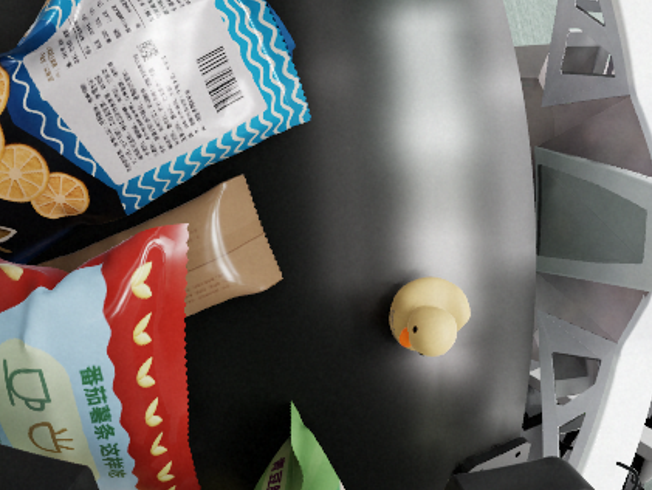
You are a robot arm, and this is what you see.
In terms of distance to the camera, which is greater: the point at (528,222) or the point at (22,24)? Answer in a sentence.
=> The point at (528,222) is farther.
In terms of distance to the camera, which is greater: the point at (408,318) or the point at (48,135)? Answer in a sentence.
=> The point at (408,318) is farther.
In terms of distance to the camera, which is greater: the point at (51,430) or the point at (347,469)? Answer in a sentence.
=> The point at (347,469) is farther.
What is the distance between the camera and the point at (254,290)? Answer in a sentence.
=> I'd estimate 0.202 m.
